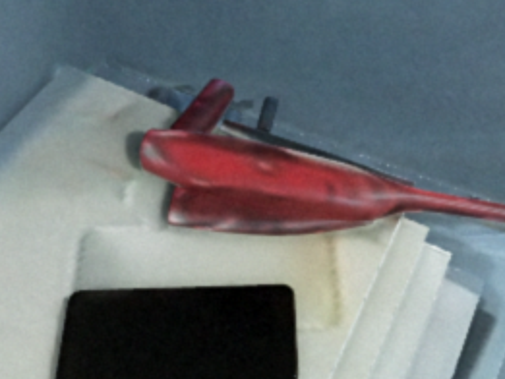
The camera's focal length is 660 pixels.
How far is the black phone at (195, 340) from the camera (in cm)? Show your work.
Actual span: about 14.7 cm
Edges: (60, 344), (297, 337)
Span in the image = sqrt((297 - 60)^2 + (344 - 337)^2) = 237 px
Depth = focal length * actual span / span in the image = 660 * 14.7 / 237 = 40.9 cm
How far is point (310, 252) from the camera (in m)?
0.459
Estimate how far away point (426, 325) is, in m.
0.478
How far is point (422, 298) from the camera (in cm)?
47.3
